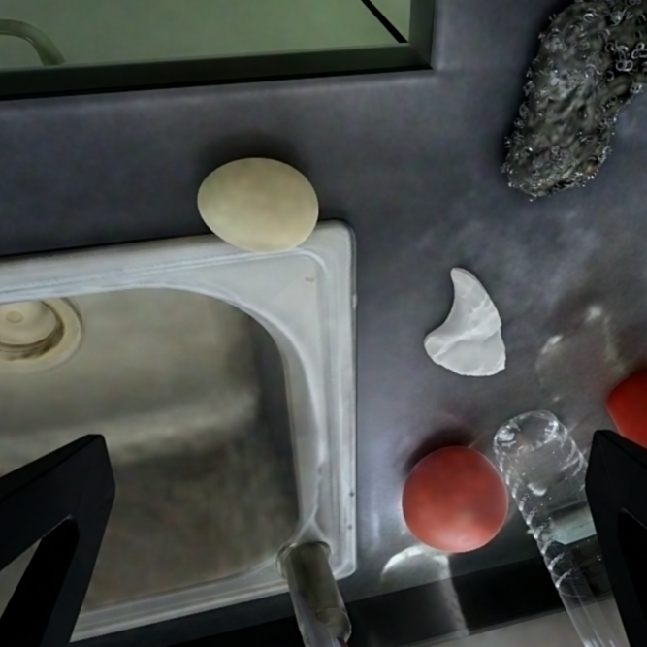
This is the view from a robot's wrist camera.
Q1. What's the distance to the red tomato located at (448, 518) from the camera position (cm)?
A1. 43.3 centimeters

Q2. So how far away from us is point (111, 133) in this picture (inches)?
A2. 10.8 inches

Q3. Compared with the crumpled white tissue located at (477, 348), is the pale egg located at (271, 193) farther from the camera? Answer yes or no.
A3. No

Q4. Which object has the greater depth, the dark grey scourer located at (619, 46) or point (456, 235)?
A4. Point (456, 235)

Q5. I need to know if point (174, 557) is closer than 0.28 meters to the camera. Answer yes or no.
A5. No

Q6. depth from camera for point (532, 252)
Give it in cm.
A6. 36.3 centimeters

